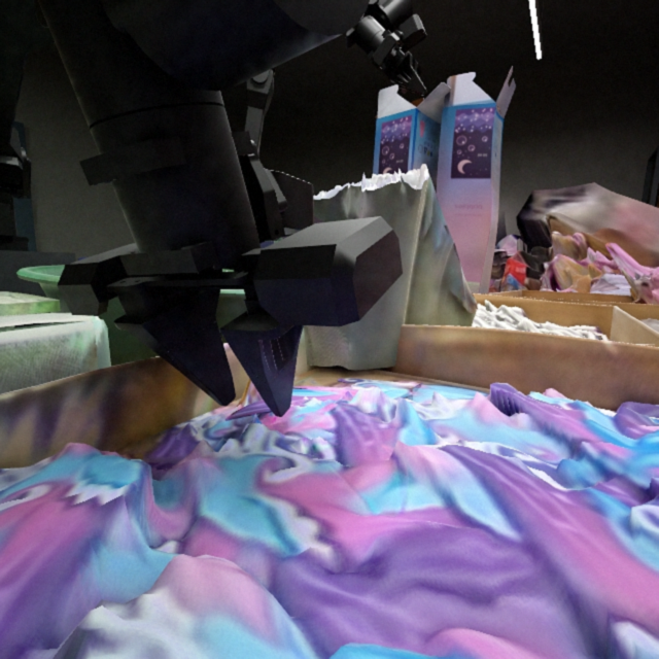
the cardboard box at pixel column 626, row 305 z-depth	58.2 cm
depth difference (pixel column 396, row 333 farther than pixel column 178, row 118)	21.6 cm
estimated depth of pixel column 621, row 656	8.2 cm
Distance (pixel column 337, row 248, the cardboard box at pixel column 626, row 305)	63.9 cm
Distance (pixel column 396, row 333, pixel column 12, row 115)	47.0 cm
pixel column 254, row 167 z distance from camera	18.6 cm
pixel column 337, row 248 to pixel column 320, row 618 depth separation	4.1 cm
